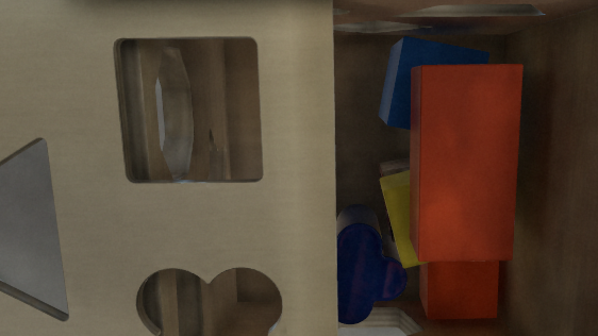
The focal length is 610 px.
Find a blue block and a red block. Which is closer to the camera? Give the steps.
Blue block: pixel (400, 55), depth ≈ 20.2 cm
Red block: pixel (444, 151), depth ≈ 18.1 cm
Depths: 18.1 < 20.2
Closer to the camera: red block
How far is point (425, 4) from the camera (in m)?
0.159
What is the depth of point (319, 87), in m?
0.149
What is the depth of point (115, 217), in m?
0.157
